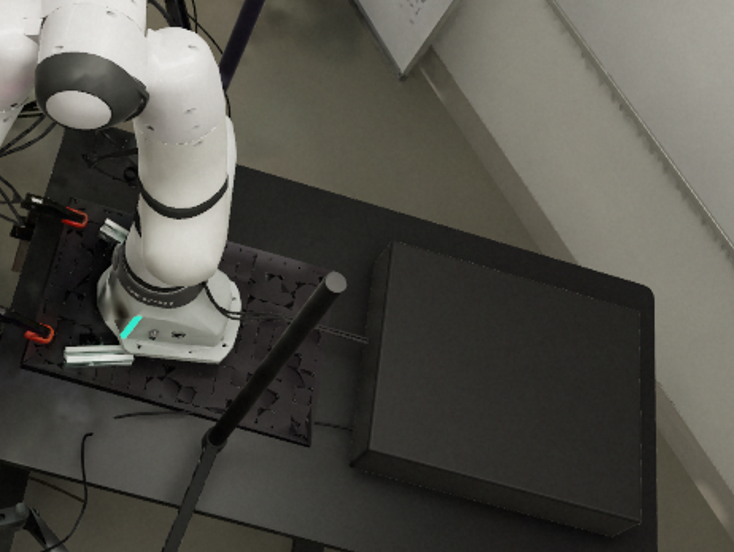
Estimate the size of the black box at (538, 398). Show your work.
Actual span ≈ 45.2 cm
Edge pixels: (362, 351), (639, 425)
Apparent span = sqrt((639 - 362)^2 + (425 - 351)^2) = 287 px
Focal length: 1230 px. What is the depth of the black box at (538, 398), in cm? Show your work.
Distance from the camera = focal length * actual span / apparent span = 1230 * 45.2 / 287 = 193.7 cm
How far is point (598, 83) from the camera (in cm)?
285.6
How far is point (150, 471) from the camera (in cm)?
179.7
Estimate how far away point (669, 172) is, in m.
2.748
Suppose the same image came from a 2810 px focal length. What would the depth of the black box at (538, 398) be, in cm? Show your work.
Distance from the camera = focal length * actual span / apparent span = 2810 * 45.2 / 287 = 442.6 cm
